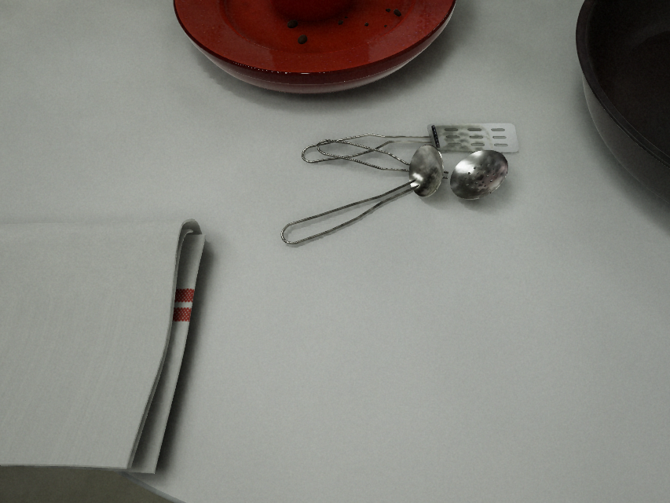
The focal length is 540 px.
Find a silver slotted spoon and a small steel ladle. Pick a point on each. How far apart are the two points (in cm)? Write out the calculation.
Silver slotted spoon: at (501, 173), depth: about 39.8 cm
Small steel ladle: at (425, 181), depth: about 41.1 cm
Difference in the image plane: about 5.6 cm
Depth difference = 41.1 - 39.8 = 1.3 cm
Total distance = sqrt(difference in the image plane^2 + depth difference^2) = sqrt(5.6^2 + 1.3^2) = 5.7 cm
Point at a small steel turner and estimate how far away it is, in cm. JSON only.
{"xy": [438, 142], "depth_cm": 43.3}
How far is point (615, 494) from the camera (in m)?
0.304
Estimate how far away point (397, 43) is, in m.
0.451
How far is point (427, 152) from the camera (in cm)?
40.5
